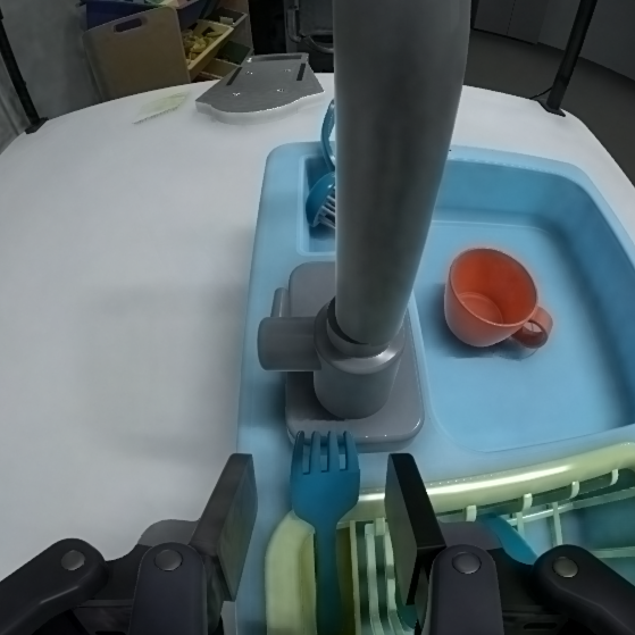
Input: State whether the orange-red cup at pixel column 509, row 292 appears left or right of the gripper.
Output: right
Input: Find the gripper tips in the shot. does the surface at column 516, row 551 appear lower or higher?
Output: lower
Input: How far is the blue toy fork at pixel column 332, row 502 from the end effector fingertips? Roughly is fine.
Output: approx. 2 cm
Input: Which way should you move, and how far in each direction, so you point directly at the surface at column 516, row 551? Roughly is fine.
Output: right: 8 cm, down: 5 cm
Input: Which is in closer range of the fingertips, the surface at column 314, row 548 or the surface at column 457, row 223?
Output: the surface at column 314, row 548
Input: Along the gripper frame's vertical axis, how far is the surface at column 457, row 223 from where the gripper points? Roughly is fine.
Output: up: 9 cm
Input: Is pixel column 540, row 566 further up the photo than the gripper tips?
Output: no
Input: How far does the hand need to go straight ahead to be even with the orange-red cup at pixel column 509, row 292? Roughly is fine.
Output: approx. 14 cm
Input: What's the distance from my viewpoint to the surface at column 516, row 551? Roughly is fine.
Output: approx. 12 cm
